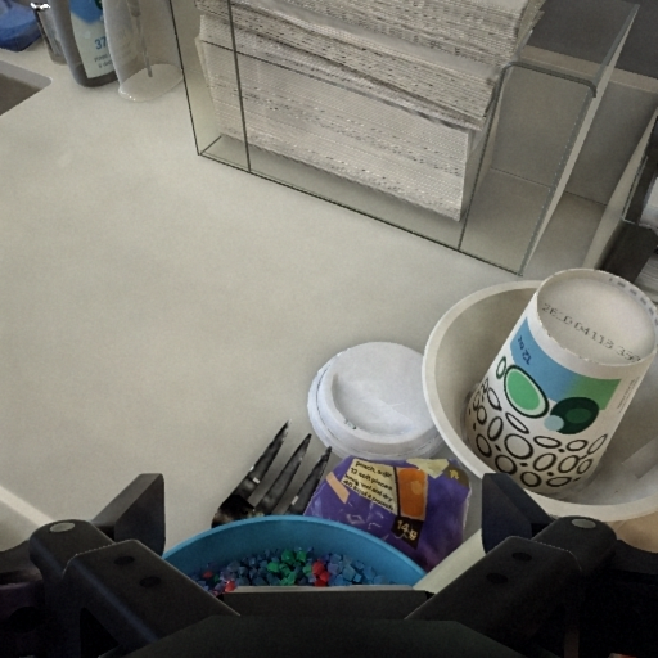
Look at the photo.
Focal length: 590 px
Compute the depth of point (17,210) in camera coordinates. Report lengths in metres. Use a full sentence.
By my estimate, point (17,210) is 0.490 meters from the camera.
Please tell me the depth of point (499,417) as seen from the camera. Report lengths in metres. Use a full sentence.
Point (499,417) sits 0.324 meters from the camera.
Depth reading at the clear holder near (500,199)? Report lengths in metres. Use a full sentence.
The range from the camera to the clear holder near (500,199) is 0.412 meters.
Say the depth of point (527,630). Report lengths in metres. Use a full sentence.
By my estimate, point (527,630) is 0.079 meters from the camera.
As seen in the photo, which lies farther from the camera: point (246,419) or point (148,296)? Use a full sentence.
Of point (246,419) and point (148,296), the one farther from the camera is point (148,296).
